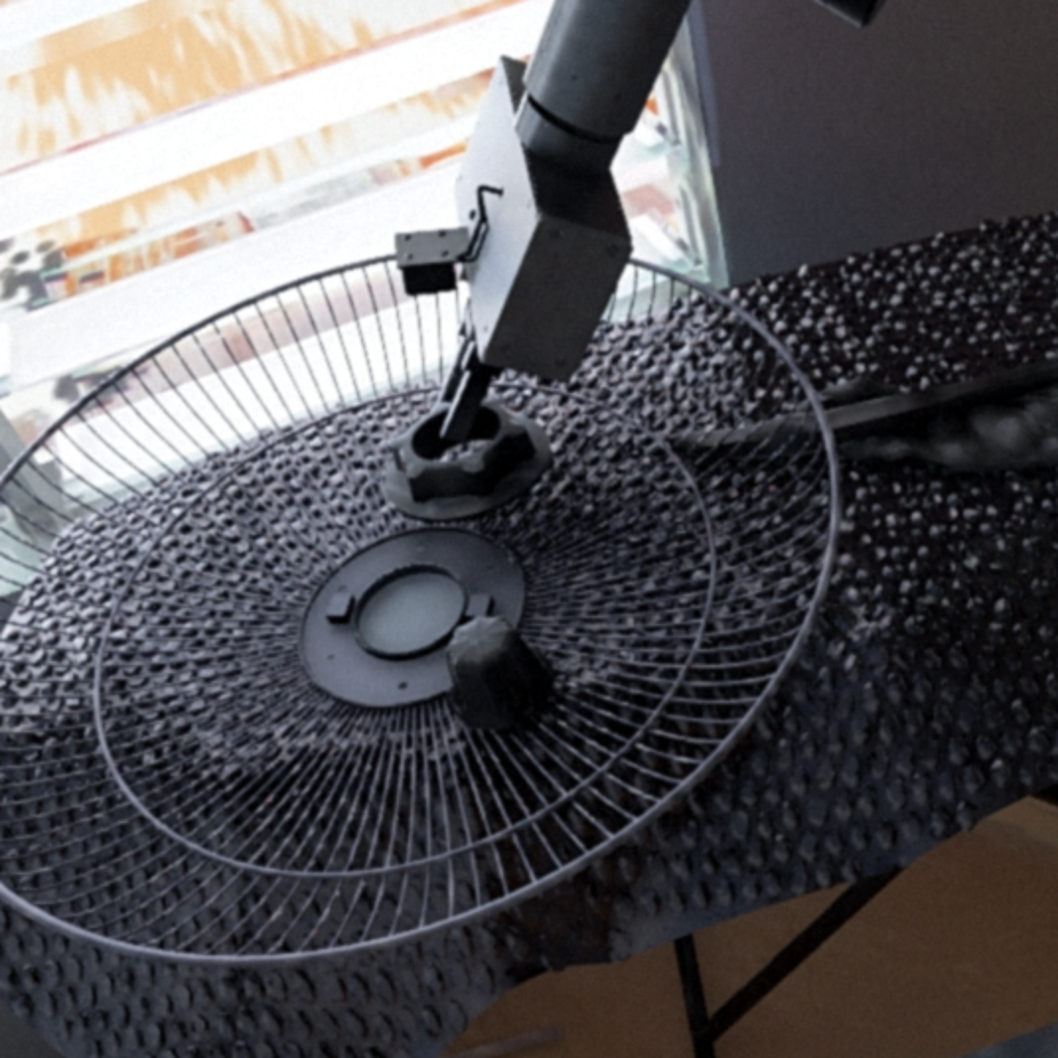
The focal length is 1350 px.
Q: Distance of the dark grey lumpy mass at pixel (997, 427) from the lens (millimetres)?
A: 667 mm
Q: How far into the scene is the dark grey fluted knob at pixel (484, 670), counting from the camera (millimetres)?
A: 578 mm
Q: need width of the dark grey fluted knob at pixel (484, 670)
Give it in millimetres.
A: 48 mm
